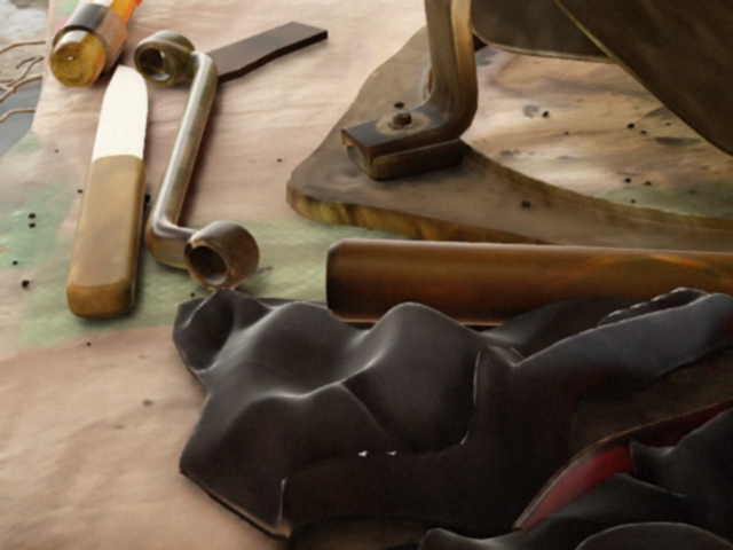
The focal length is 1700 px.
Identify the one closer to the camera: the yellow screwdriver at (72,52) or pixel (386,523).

Pixel (386,523) is in front.

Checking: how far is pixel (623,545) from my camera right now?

33.6 cm.

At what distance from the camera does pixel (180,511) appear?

Around 40.3 cm.

